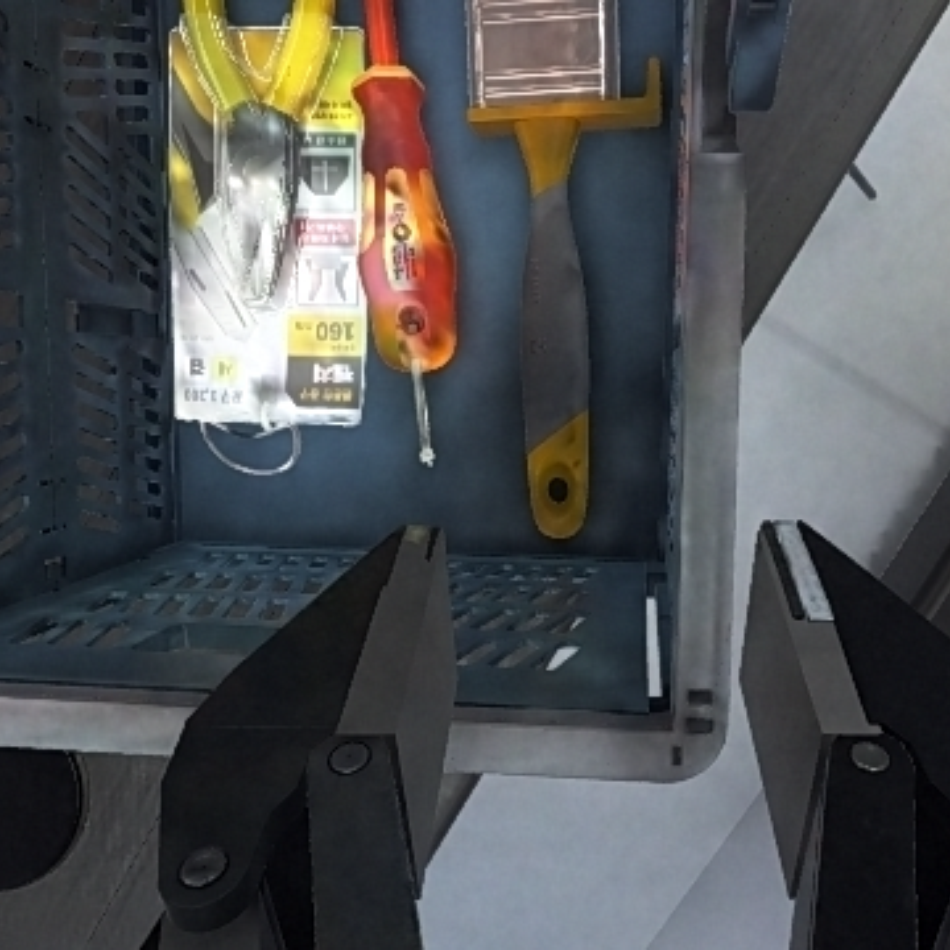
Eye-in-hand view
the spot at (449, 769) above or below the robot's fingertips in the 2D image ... Below.
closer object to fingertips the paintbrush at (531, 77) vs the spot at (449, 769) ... The spot at (449, 769).
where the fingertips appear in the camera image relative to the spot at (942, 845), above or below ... Above.
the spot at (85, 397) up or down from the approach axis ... Down.
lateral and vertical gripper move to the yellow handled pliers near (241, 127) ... Left by 11.7 cm; up by 3.4 cm.
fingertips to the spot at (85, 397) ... 21.2 cm.
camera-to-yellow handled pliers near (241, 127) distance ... 29.0 cm.
